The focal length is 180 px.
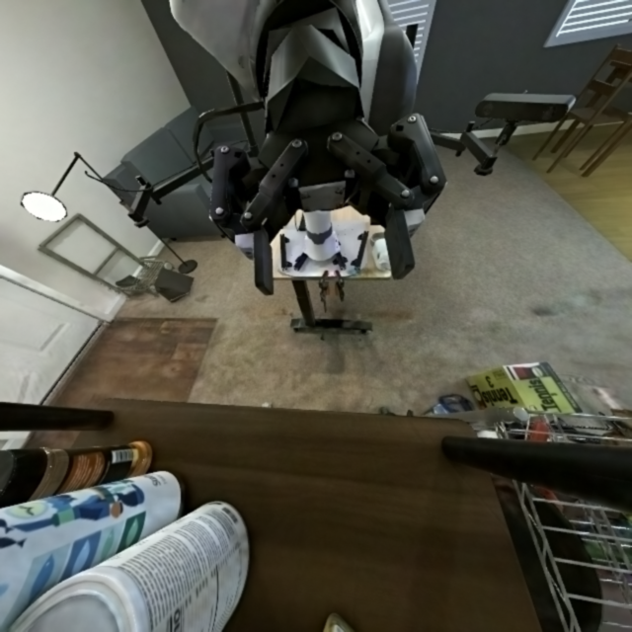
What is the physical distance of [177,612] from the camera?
0.403 feet

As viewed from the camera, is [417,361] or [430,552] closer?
[430,552]

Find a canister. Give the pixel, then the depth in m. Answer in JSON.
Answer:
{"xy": [208, 558], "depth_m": 0.161}

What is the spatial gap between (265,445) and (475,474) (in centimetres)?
26.9

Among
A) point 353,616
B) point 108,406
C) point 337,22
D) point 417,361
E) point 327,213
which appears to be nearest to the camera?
point 337,22

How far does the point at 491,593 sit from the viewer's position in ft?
0.58

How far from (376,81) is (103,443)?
0.61 meters

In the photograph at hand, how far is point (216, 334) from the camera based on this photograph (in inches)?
64.16

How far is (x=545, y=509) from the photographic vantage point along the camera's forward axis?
1.471 feet

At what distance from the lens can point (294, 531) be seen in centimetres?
21.3

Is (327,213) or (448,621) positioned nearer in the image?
(448,621)

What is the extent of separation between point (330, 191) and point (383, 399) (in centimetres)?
134.2

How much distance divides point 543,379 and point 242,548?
140.6cm

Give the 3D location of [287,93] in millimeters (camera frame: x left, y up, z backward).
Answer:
(17, 136, -111)

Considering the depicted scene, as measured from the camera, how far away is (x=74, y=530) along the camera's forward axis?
14.0 cm

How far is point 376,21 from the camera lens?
212 mm

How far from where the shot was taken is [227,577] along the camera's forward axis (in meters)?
0.17

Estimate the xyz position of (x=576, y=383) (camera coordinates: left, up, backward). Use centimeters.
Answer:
(-163.7, -42.6, -115.0)
